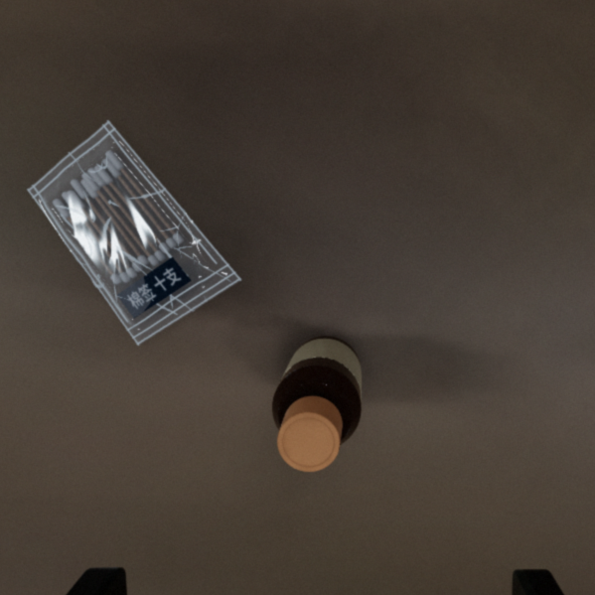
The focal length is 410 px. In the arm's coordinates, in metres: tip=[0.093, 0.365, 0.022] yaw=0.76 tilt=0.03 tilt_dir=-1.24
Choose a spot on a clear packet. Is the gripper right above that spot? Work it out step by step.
Clear packet: pixel (102, 212)
Where the gripper would land: (342, 391)
Offset right in the picture ~ -0.142 m
Offset up in the picture ~ 0.086 m
Picture right, in the arm's axes = (cos(yaw), sin(yaw)) = (cos(0.76), sin(0.76)) = (0.725, 0.689)
Picture up, in the arm's axes = (-sin(yaw), cos(yaw)) = (-0.689, 0.725)
Move = offset right * picture right + offset up * picture up = -0.142 * (0.725, 0.689) + 0.086 * (-0.689, 0.725) = (-0.162, -0.035) m
Goal = tip + move = (0.093, 0.365) + (-0.162, -0.035) = (-0.069, 0.330) m
Distance to move = sqrt((-0.162)**2 + (-0.035)**2) = 0.166 m
Lined up (within 0.02 m)? 0.166 >= 0.02, so no
